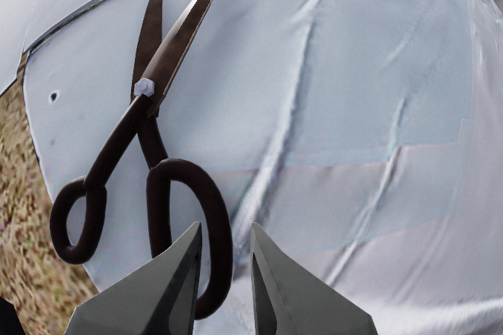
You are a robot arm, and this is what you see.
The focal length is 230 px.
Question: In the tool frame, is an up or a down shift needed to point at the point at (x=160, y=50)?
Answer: Up.

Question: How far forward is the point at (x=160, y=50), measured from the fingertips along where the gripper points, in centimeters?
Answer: Around 6.0 cm.

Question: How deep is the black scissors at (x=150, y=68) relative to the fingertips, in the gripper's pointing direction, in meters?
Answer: Around 0.052 m.

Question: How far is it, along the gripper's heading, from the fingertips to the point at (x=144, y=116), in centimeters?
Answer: Around 3.2 cm.

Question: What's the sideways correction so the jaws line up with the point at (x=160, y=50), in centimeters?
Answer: Left by 4.2 cm.

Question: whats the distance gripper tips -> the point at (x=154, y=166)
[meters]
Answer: Around 0.049 m.

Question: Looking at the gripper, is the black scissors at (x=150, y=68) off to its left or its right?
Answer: Left.

